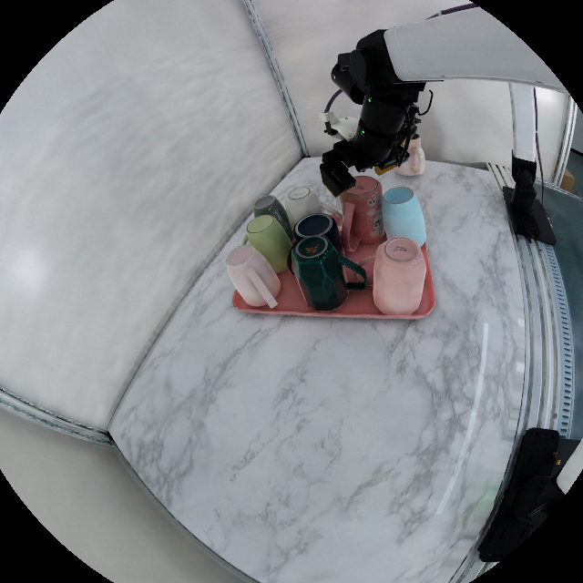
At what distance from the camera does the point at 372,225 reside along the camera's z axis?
420 mm

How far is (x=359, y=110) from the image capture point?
0.65 m

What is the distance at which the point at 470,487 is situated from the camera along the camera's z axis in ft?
0.54

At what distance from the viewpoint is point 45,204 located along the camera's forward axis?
231 mm

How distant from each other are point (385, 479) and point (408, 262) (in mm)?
288

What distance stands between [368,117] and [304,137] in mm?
752

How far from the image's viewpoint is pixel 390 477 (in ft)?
0.72

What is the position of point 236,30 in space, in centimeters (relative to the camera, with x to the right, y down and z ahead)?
(-17.8, -84.1, 40.2)

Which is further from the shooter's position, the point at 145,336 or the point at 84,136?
the point at 145,336

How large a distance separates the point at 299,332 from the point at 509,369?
0.36 meters

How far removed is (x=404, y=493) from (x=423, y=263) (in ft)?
1.01

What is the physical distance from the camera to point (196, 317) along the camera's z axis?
49.0cm

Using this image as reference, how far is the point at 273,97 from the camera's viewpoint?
2.146 ft

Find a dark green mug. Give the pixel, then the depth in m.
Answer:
[333, 287], 0.355 m

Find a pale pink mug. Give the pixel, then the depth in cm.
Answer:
(244,263), 38.0 cm

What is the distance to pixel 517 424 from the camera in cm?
18.5

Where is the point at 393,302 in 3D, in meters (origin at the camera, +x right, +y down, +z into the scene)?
(0.151, 0.017, 0.325)

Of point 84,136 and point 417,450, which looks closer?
point 417,450

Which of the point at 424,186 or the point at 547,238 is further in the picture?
the point at 424,186
